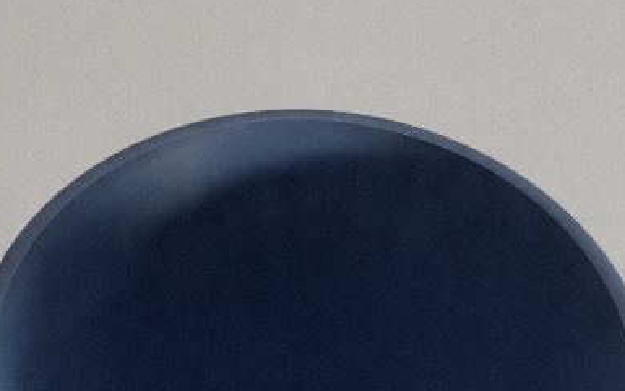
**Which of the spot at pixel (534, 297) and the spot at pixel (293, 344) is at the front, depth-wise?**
the spot at pixel (534, 297)

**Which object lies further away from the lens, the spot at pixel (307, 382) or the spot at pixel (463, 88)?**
the spot at pixel (463, 88)

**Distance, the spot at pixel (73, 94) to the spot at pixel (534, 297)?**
~627 mm

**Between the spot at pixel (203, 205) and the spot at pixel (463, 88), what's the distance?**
~610 mm

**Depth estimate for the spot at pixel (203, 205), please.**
~153 mm

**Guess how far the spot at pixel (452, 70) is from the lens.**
~730 mm

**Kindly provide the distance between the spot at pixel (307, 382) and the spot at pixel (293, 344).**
~10 mm

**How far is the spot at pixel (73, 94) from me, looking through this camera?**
~724 mm

